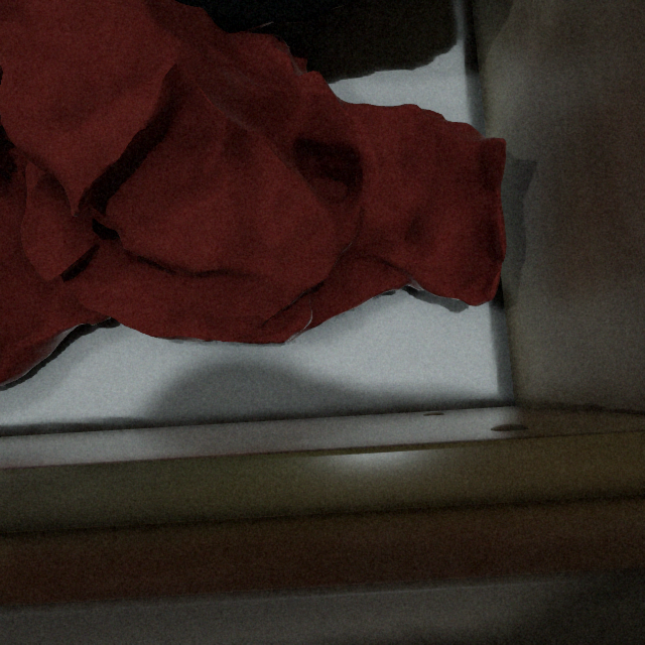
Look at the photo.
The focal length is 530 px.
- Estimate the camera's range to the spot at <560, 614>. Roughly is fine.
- 6 cm
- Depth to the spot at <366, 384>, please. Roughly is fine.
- 24 cm
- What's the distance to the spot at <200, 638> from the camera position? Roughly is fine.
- 6 cm
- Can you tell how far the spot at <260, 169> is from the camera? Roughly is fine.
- 17 cm
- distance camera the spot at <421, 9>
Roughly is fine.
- 26 cm
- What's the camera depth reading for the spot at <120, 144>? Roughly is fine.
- 15 cm
